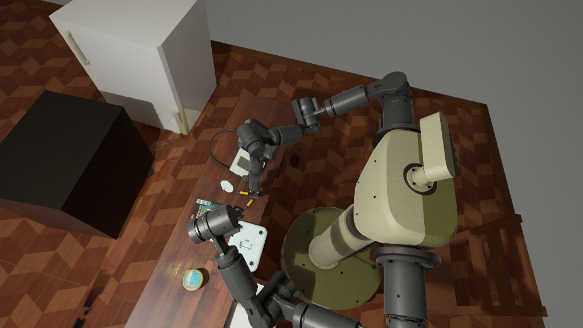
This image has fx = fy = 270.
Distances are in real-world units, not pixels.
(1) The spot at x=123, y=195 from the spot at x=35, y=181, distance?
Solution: 473 mm
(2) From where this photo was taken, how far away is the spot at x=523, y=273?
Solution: 1094 mm
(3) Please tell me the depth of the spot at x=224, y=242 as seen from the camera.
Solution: 638 mm
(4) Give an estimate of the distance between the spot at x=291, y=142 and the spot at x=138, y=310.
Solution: 788 mm
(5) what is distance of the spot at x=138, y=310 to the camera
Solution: 927 mm
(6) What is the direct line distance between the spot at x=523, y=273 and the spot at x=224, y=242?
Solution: 1225 mm
